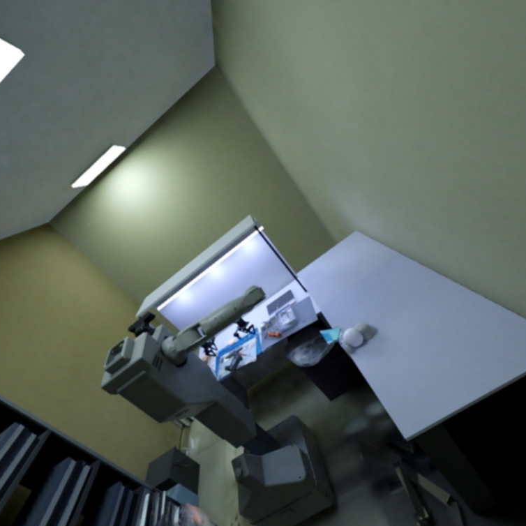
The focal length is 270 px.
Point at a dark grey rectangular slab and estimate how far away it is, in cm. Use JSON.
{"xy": [282, 301], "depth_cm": 226.1}
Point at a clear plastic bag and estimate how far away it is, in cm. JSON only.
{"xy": [304, 354], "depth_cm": 198.3}
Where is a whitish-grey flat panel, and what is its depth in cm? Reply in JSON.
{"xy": [248, 345], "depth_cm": 212.5}
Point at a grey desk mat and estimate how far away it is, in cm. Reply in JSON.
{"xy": [301, 309], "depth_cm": 204.1}
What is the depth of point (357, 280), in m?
1.832
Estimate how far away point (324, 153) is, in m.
1.783
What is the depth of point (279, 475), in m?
1.529
